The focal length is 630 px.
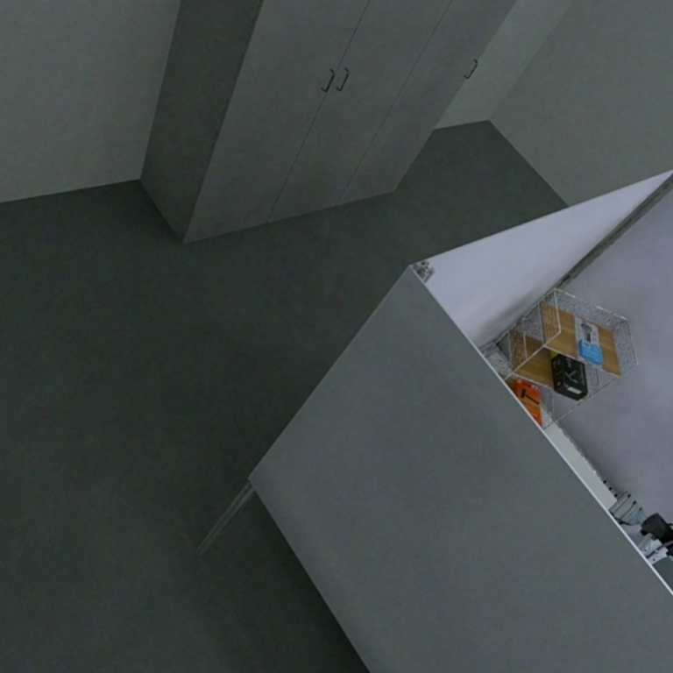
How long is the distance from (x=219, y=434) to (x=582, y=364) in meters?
1.467

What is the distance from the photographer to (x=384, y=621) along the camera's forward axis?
156.8 cm

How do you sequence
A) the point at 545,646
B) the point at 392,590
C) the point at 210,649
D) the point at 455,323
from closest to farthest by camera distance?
the point at 455,323, the point at 545,646, the point at 392,590, the point at 210,649

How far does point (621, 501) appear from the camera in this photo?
2.337 m

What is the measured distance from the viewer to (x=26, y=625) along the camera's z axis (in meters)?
2.034

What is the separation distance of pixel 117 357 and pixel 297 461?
1368 mm

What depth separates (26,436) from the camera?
2.361m

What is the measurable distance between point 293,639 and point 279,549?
33.1 centimetres

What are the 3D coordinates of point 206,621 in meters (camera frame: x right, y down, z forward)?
(-0.462, 1.013, 2.254)

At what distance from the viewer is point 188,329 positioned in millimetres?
2921

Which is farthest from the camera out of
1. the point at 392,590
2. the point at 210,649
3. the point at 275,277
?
the point at 275,277

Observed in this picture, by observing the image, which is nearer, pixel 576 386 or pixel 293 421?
pixel 293 421

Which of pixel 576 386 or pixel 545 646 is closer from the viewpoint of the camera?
pixel 545 646

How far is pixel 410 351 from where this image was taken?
1206 millimetres

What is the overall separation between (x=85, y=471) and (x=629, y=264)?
6.803ft

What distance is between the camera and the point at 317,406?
1489mm

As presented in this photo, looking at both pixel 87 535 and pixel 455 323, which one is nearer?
pixel 455 323

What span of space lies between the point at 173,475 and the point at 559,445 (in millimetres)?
1491

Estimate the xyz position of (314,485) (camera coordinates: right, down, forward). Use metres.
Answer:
(-0.057, 0.377, 1.609)

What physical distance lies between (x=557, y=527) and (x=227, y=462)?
5.800 ft

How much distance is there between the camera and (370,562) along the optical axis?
5.023ft

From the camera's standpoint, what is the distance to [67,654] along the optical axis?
2.035 metres

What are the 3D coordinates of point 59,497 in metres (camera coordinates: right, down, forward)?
(-1.001, 0.580, 2.288)
